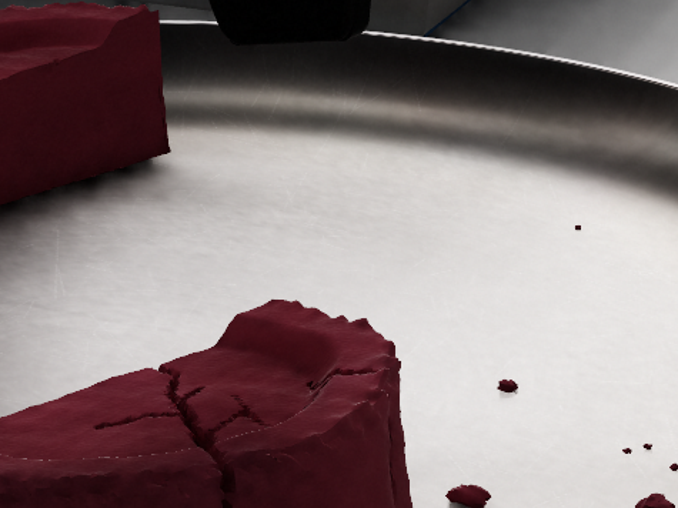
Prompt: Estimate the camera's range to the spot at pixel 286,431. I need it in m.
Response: 0.41

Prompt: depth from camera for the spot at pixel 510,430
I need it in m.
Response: 0.49

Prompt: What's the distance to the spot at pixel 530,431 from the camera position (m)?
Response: 0.49

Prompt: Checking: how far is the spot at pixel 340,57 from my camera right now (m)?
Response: 0.61

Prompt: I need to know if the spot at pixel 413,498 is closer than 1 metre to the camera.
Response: yes

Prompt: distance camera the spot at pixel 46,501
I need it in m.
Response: 0.41

